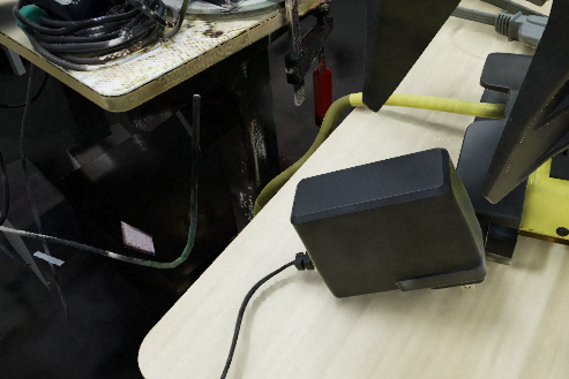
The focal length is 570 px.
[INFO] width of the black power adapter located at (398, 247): 8.2 centimeters.
